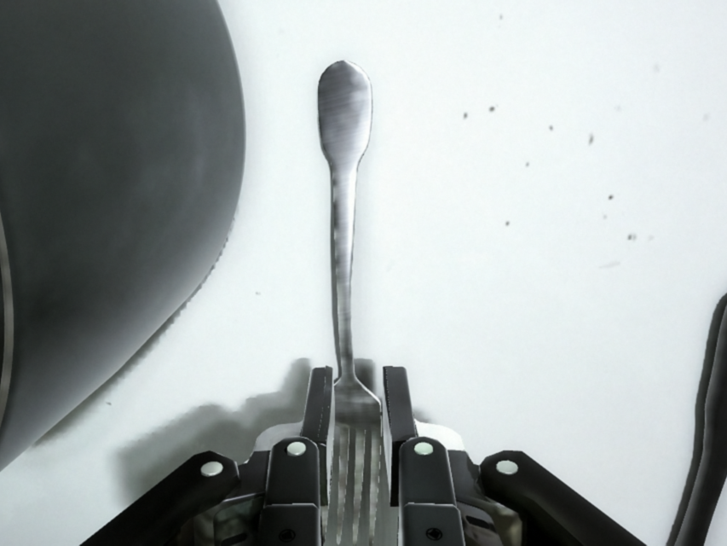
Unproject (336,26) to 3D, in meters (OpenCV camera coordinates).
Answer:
(-0.008, -0.076, 0.192)

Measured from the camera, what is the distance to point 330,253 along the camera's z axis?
8.70 inches

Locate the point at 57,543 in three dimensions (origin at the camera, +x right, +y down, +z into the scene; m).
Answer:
(-0.152, 0.134, 0.310)

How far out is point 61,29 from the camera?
0.372 ft

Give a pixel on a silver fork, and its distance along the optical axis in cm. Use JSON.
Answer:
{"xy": [336, 101], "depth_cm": 19.7}

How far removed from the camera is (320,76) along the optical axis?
0.653 ft

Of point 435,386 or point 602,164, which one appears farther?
point 435,386

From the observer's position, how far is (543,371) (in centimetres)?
21.9

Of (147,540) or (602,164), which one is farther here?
(602,164)

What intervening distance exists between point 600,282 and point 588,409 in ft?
0.158

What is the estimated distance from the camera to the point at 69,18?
0.380ft

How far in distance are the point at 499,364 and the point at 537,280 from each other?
3.5cm

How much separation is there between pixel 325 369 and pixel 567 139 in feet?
0.329

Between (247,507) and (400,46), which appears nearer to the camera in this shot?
(247,507)

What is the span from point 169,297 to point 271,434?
0.157ft

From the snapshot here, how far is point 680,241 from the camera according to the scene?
0.632ft

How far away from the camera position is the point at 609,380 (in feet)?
0.705

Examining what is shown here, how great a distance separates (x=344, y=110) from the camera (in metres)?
0.198
